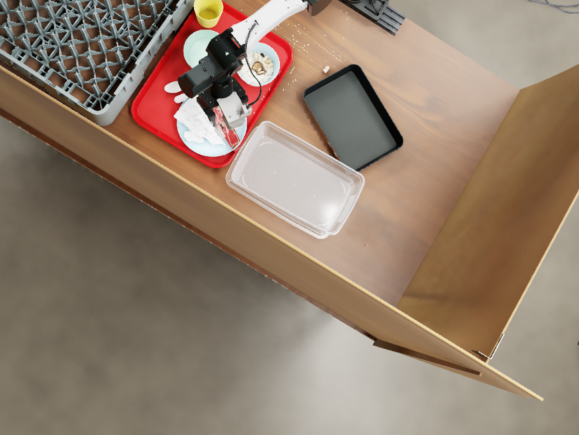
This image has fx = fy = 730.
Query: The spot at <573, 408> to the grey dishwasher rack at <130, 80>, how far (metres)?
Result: ~2.07 m.
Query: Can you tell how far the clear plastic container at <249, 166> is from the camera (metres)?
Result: ~1.96 m.
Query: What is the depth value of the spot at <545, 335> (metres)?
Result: ~2.81 m.
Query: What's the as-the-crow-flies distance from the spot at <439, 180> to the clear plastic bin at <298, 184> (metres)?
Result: ~0.40 m.
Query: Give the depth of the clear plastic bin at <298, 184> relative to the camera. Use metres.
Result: ~1.97 m.
